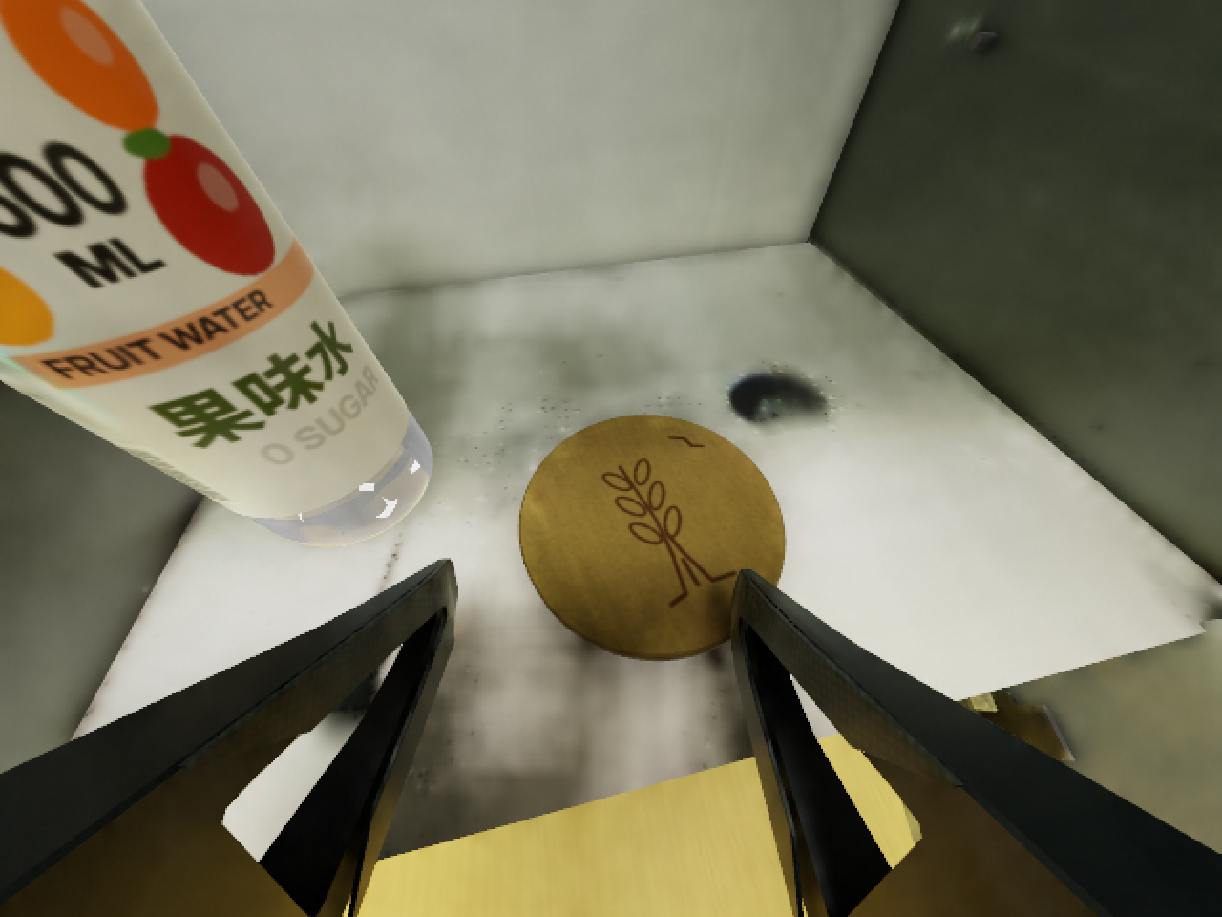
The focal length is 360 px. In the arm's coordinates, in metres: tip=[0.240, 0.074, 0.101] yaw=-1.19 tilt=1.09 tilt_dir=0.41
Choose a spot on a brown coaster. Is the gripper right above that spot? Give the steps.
Brown coaster: pixel (600, 532)
Spot straight below the gripper: (597, 603)
Offset right in the image ≈ 0.000 m
Offset up in the image ≈ 0.025 m
Image right, in the arm's axes = (cos(yaw), sin(yaw)) = (cos(-1.19), sin(-1.19)) = (0.372, -0.928)
Image up, in the arm's axes = (-sin(yaw), cos(yaw)) = (0.928, 0.372)
Move = offset right × image right + offset up × image up = 0.000 × (0.372, -0.928) + 0.025 × (0.928, 0.372) = (0.023, 0.009) m
Target = tip + move = (0.240, 0.074) + (0.023, 0.009) = (0.263, 0.083) m
Length of the move = √(0.023² + 0.009²) = 0.025 m
Lined up (within 0.02 m)? 0.025 ≥ 0.02, so no
